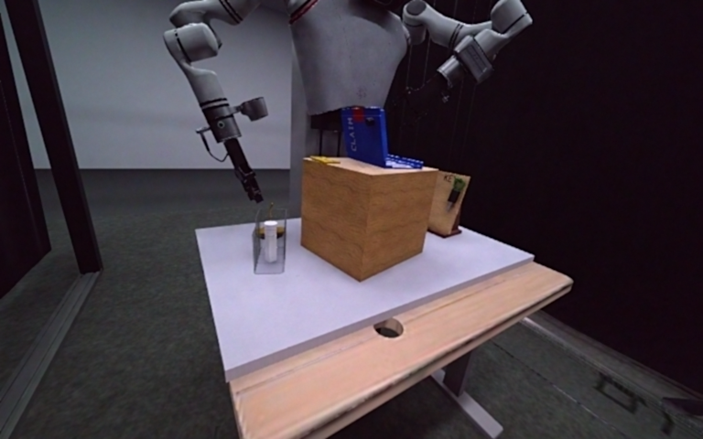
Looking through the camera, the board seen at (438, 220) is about 0.838 m away.
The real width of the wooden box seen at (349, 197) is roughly 0.313 m.
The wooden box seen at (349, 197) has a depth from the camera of 0.508 m.
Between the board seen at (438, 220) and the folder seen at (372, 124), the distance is 0.436 m.
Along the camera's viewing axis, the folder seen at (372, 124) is 0.526 m out.
